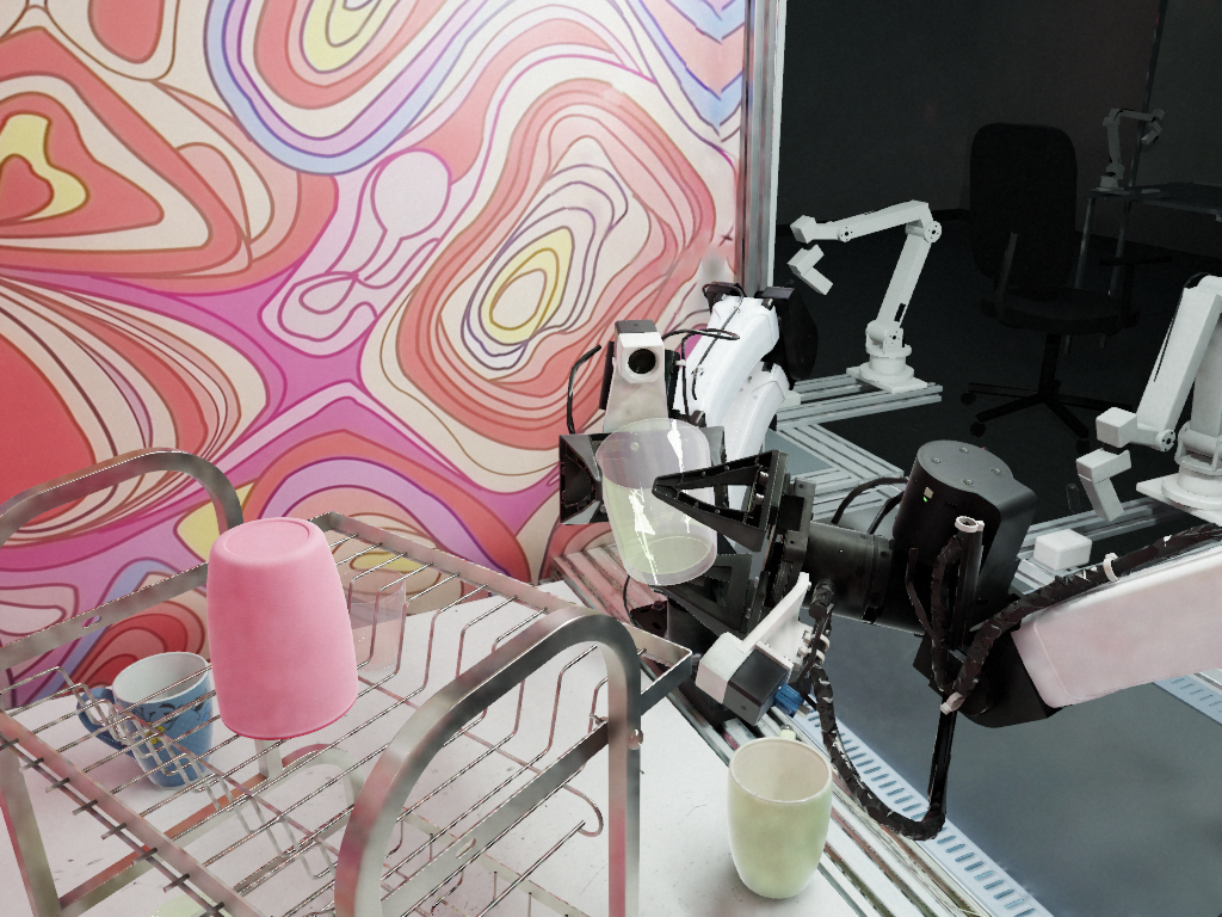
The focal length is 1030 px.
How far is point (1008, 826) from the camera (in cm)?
88.6
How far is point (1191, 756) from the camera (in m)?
0.97
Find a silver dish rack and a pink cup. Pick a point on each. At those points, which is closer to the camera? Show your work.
Silver dish rack: at (366, 838), depth ~ 34.8 cm
Pink cup: at (304, 619), depth ~ 53.9 cm
Compare the depths: 34.8 < 53.9
Closer to the camera: silver dish rack
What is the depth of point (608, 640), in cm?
44.5
